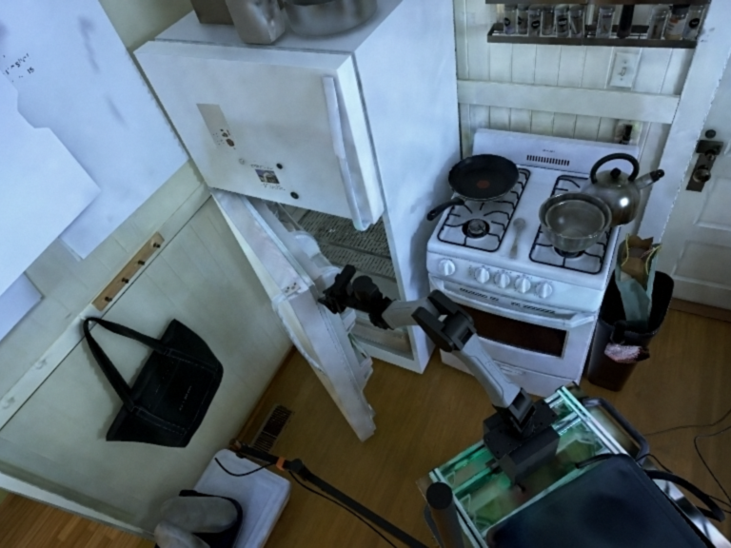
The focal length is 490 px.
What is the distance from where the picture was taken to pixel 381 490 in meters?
2.155

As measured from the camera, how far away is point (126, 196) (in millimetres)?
1584

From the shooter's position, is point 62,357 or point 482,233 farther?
point 482,233

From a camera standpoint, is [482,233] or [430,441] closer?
[482,233]

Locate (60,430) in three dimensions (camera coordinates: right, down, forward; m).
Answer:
(-0.976, 0.502, 1.584)

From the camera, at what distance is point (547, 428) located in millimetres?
1259

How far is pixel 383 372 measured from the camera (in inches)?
99.03

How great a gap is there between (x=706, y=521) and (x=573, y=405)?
411mm

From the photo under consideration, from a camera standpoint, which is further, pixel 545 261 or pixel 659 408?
pixel 659 408

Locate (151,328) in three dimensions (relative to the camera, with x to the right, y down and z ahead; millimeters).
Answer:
(-786, 202, 1814)

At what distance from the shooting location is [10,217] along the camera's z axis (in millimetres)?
1300

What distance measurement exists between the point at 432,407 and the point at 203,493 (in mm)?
1100

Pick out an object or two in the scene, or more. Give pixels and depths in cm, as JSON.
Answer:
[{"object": "paper bag", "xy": [642, 262], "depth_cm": 174.2}, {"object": "black tote bag", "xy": [190, 370], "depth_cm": 188.4}, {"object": "black frying pan", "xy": [503, 177], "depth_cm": 186.4}, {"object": "large pan", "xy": [319, 22], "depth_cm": 124.0}, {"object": "fridge door", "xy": [292, 285], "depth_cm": 144.5}, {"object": "freezer door", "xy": [326, 162], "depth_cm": 141.2}]

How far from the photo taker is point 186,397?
6.130 ft

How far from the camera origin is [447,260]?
5.697 ft

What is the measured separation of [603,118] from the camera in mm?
1764

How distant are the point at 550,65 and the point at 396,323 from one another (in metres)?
1.125

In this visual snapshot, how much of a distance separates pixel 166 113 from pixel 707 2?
5.416 ft
